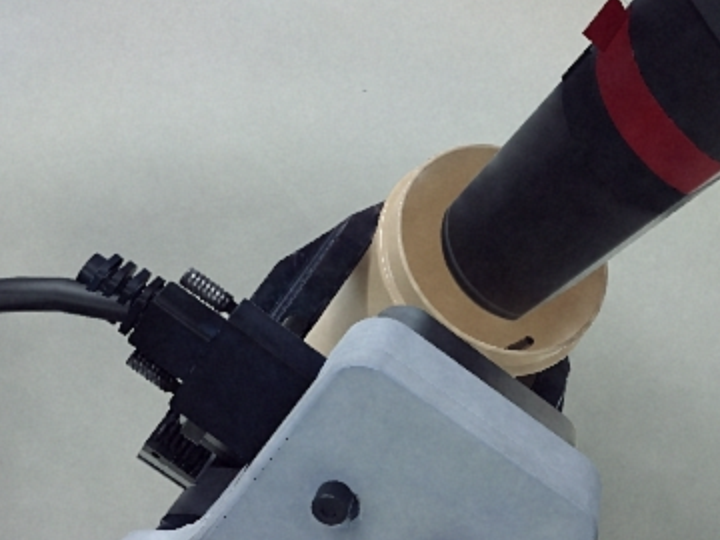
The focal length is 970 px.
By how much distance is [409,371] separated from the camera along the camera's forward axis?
0.136 meters

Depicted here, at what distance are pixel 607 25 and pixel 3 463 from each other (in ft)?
0.901

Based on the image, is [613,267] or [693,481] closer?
[693,481]

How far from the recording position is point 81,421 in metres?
0.361

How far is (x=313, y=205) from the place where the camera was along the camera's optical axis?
0.453 m

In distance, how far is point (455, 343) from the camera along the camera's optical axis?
0.515 ft

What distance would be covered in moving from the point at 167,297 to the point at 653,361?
26.8 cm

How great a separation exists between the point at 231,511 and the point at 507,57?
0.446 meters

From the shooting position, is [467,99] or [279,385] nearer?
[279,385]

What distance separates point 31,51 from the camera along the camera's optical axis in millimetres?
569

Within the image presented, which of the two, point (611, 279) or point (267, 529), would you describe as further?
point (611, 279)

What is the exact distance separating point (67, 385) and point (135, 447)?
4.3cm

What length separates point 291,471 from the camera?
0.143 metres

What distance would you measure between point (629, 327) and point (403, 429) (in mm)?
271

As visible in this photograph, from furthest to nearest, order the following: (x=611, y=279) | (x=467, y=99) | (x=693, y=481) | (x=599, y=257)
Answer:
1. (x=467, y=99)
2. (x=611, y=279)
3. (x=693, y=481)
4. (x=599, y=257)

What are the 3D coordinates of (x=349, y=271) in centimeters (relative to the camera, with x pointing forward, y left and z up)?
(23.3, 0.3, 0.0)

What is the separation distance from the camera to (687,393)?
36.1 cm

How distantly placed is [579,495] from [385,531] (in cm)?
2.9

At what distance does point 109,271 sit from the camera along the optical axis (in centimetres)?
14.9

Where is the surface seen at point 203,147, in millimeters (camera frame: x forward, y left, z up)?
(491, 79, 62)

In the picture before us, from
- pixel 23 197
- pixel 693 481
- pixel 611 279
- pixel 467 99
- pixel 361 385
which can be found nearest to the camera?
pixel 361 385

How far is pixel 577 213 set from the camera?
0.179m

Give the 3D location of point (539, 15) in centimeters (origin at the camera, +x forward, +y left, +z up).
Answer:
(58.9, -11.1, 15.8)
